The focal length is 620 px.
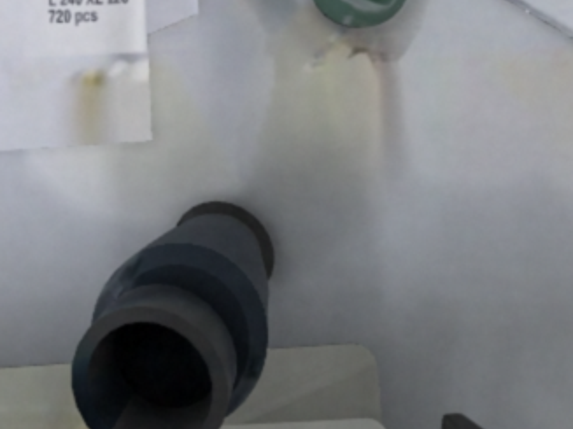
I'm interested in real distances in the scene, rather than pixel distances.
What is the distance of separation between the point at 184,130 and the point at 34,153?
75 mm

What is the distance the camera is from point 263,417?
1.009 feet

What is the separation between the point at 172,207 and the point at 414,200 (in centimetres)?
12.0

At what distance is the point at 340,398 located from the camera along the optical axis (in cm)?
31.1

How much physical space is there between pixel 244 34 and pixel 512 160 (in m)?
0.151

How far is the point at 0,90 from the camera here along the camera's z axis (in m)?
0.295

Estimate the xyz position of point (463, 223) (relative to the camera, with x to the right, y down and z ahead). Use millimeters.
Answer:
(87, 2, 319)

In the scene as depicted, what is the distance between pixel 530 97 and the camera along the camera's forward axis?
0.323 metres

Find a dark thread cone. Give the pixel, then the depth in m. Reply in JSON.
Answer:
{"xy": [216, 267], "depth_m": 0.130}

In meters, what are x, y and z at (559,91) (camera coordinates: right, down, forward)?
(0.141, -0.066, 0.325)

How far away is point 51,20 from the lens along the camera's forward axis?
297mm

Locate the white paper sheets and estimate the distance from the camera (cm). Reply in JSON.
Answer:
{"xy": [18, 42], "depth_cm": 29.5}

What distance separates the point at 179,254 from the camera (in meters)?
0.130

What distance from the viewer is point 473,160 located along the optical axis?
0.320 metres

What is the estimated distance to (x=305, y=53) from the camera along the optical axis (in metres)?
0.312

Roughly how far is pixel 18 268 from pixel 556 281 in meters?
0.263
